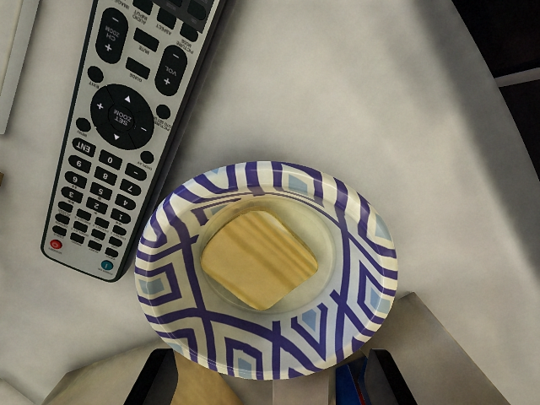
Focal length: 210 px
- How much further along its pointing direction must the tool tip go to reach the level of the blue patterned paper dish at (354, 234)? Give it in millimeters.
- 35 mm
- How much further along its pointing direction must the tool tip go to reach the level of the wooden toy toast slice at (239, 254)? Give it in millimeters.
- 50 mm
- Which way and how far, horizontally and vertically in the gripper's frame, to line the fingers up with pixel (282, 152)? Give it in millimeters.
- 7 mm right; 78 mm up
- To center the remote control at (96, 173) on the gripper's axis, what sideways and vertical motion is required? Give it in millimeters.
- 93 mm left; 69 mm up
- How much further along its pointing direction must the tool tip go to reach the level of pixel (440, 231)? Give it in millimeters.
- 61 mm
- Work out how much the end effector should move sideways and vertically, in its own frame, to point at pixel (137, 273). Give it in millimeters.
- 73 mm left; 17 mm up
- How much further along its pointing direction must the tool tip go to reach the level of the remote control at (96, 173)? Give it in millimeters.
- 39 mm
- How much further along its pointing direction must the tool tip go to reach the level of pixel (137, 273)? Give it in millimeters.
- 24 mm
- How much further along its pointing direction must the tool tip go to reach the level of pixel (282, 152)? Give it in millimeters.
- 62 mm
